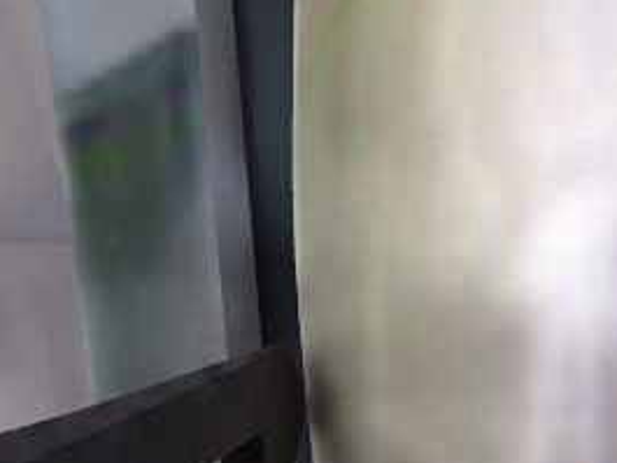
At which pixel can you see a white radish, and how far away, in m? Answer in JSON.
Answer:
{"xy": [550, 294], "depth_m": 0.055}

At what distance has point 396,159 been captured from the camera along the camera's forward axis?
7.1 cm

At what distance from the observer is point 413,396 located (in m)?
0.067

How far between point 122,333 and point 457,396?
0.070 meters

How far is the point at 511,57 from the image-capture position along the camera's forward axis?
0.062 m

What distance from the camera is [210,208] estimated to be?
10.8 centimetres

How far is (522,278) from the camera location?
57 mm

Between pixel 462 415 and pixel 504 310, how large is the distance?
15 millimetres

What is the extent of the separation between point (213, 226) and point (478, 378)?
6.2cm

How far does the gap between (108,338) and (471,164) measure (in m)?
0.079

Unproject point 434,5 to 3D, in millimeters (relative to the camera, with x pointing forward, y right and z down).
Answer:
(68, 17, -28)

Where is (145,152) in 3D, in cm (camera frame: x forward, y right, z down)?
(11.2, -2.4, -1.2)

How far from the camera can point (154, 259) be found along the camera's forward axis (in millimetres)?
111

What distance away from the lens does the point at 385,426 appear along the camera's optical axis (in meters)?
0.070

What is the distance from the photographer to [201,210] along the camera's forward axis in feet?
0.356
